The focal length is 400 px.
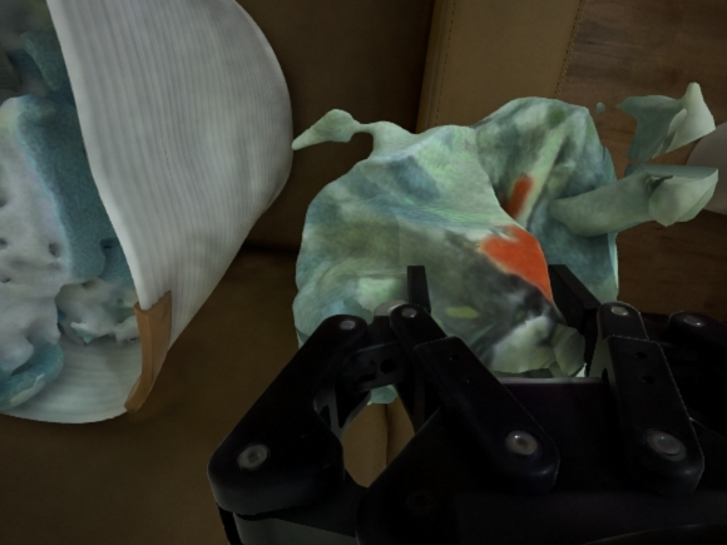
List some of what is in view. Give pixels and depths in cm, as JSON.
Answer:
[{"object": "white woven hamper", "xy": [222, 93], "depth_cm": 36.8}]

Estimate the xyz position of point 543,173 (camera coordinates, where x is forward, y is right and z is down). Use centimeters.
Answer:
(17.7, 8.4, -4.6)

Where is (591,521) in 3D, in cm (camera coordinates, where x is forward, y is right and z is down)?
(6.1, 3.7, 4.0)

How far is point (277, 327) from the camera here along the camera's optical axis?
1.702 feet

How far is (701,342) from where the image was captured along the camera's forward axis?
0.100 m

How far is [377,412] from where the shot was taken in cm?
45.0

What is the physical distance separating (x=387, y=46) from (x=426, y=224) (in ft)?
1.450

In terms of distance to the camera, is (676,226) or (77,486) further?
(676,226)

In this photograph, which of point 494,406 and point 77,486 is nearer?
point 494,406

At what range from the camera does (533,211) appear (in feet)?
0.581

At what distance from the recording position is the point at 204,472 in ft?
1.289

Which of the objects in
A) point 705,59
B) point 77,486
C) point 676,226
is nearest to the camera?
point 77,486

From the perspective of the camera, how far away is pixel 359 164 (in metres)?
0.183

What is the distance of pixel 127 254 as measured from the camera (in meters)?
0.267

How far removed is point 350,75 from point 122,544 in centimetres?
54.6

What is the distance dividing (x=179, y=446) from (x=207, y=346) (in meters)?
0.116

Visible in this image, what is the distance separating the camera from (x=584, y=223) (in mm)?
166

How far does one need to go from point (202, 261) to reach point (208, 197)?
0.055m
